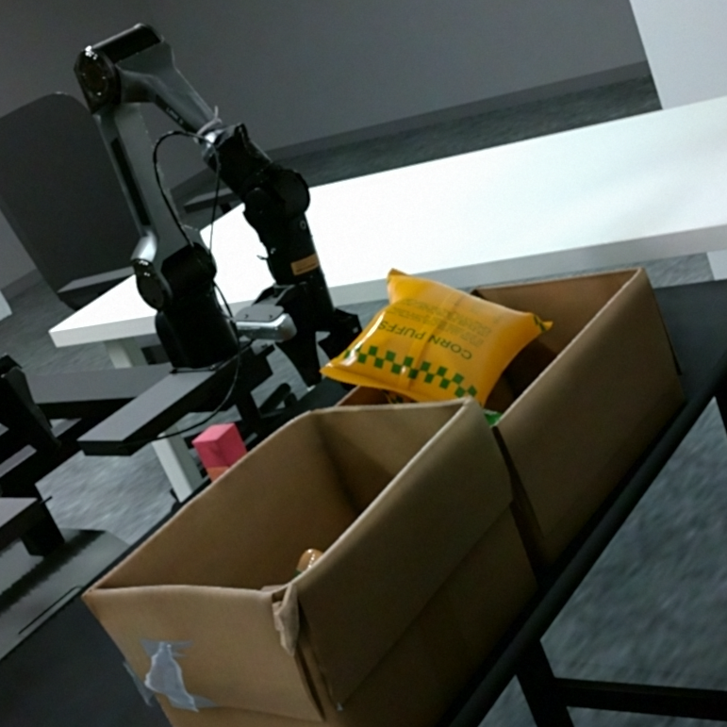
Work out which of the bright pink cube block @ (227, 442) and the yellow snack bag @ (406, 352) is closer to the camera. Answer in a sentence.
Of the bright pink cube block @ (227, 442) and the yellow snack bag @ (406, 352), nearest the camera position is the yellow snack bag.
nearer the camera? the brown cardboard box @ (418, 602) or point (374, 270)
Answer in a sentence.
Checking the brown cardboard box @ (418, 602) against point (374, 270), the one with less depth is the brown cardboard box @ (418, 602).
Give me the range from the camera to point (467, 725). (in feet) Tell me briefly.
The distance between the lens and point (467, 725) is 3.3 ft.
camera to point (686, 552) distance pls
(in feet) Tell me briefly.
Along the camera's viewing axis, point (686, 552) is 8.2 ft out.
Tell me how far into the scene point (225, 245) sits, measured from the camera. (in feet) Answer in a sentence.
In this image, the depth of point (225, 245) is roughly 8.4 ft.
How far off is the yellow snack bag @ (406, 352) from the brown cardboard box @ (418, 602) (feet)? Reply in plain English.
Straight-line distance, the brown cardboard box @ (418, 602) to the yellow snack bag @ (406, 352): 0.9 ft.
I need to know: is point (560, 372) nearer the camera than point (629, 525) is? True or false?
true
